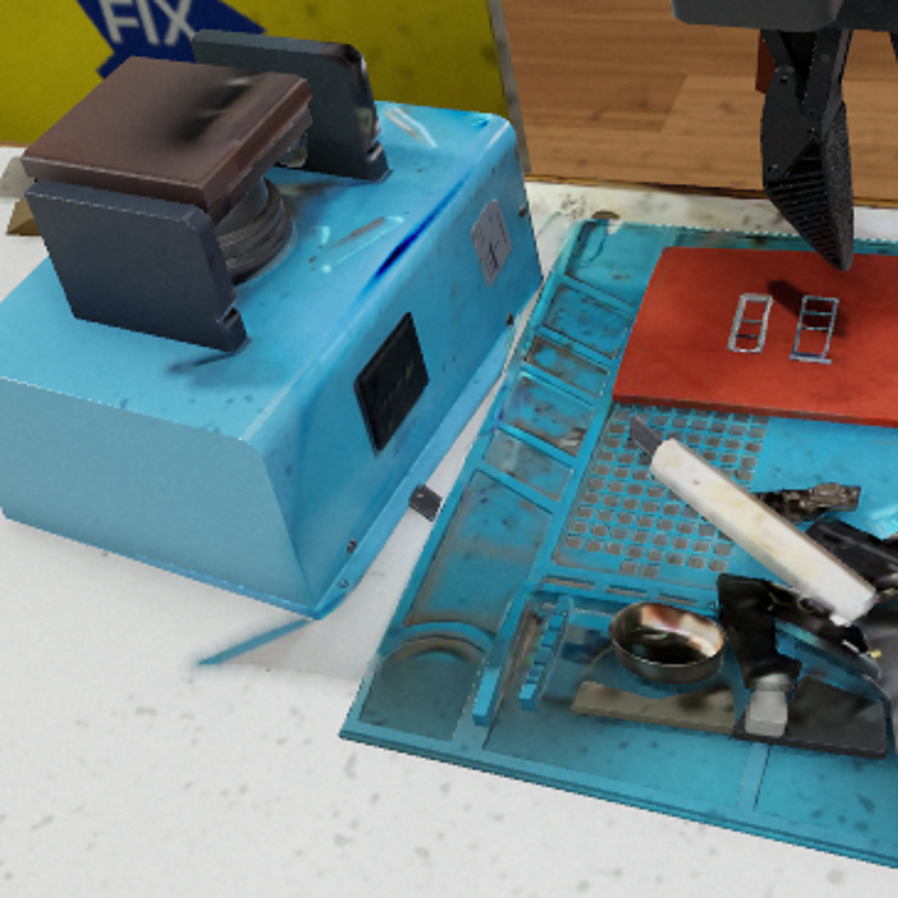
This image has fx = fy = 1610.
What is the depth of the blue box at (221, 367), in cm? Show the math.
Actual size ≈ 22.2 cm
Edges: (142, 563), (351, 47)
Size in pixels = √((351 − 142)² + (563 − 47)²) = 557 px
Depth = focal length × actual size ÷ size in pixels = 1610 × 22.2 ÷ 557 = 64.2 cm
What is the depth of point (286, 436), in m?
0.573
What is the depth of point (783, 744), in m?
0.521
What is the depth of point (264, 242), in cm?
63.7
